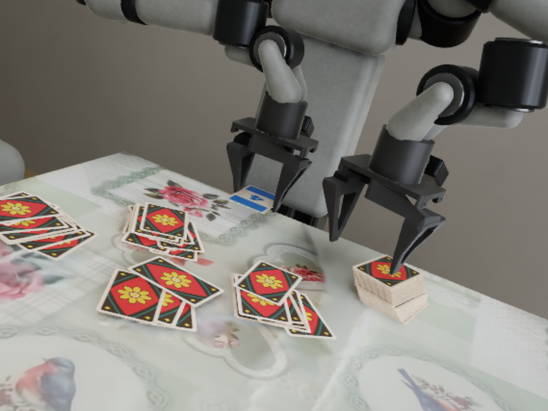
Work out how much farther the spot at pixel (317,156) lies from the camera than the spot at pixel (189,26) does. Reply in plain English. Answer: Subtracting the depth of the spot at pixel (189,26) from that of the spot at pixel (317,156) gives 8.9 inches.
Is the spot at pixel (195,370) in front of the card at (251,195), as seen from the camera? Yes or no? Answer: Yes.
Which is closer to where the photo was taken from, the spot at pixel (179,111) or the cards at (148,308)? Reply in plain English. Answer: Of the cards at (148,308) and the spot at pixel (179,111), the one nearer the lens is the cards at (148,308).
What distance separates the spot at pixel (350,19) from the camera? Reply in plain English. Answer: The spot at pixel (350,19) sits 38.2 inches from the camera.
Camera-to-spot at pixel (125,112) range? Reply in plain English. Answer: In camera coordinates, the spot at pixel (125,112) has a depth of 107.5 inches.
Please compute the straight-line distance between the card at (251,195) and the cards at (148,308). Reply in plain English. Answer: As the crow flies, the card at (251,195) to the cards at (148,308) is 12.2 inches.
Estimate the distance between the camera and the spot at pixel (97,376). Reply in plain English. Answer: The estimated depth of the spot at pixel (97,376) from the camera is 19.4 inches.
